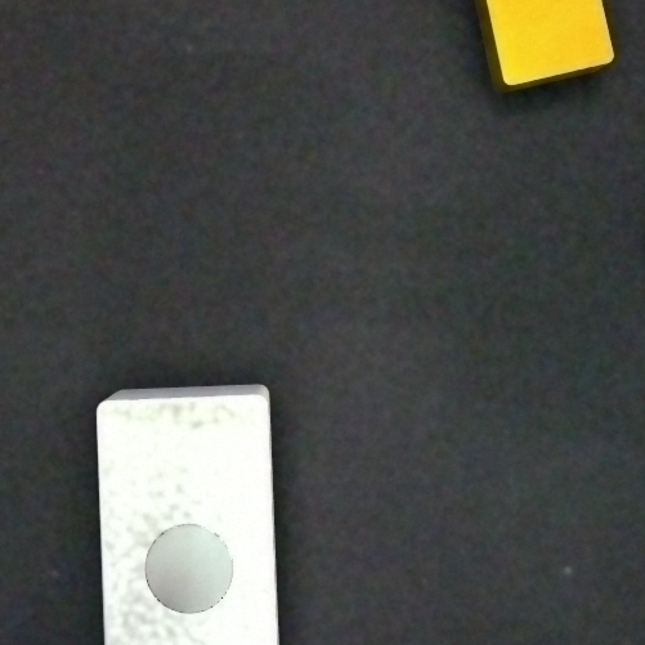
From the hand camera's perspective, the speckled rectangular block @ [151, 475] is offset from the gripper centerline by 63 millimeters down.
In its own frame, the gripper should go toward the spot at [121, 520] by 40 millimeters to the left and 72 millimeters down.
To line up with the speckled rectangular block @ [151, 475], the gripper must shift left.
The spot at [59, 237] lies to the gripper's left.
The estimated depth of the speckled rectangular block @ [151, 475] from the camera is 194 millimeters.
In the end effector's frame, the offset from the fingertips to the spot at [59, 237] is 58 millimeters to the left, 27 millimeters down and 104 millimeters forward.
